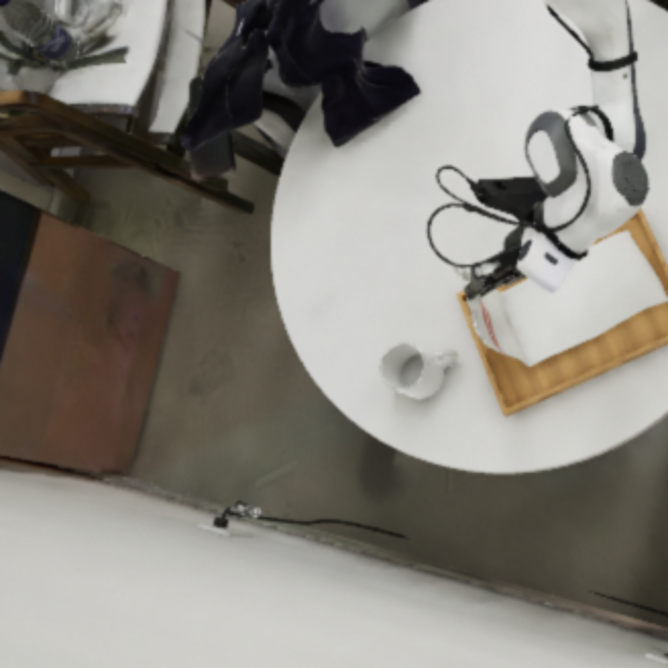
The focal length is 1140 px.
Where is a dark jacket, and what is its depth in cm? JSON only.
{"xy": [312, 49], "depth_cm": 187.1}
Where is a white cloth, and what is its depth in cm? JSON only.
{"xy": [563, 324], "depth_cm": 190.0}
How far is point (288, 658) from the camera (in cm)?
121.6
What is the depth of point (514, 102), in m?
2.046
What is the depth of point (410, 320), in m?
2.010
